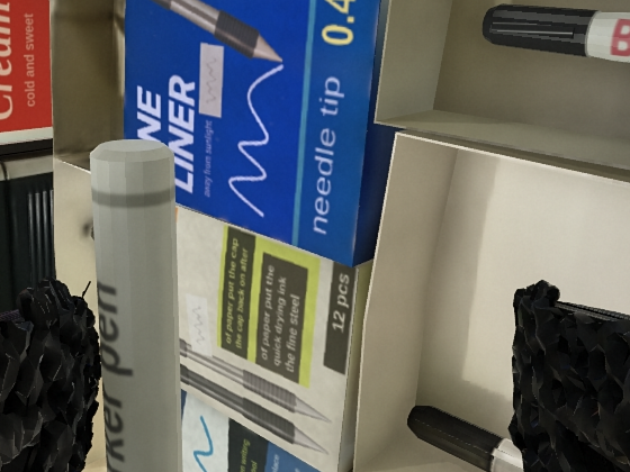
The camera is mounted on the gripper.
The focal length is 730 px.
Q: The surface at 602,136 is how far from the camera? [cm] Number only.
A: 17.5
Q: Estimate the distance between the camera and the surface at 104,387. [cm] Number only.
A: 9.0
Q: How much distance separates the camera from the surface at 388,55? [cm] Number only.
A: 17.3
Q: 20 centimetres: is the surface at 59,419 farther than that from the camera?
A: no
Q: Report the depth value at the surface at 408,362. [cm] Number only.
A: 21.6
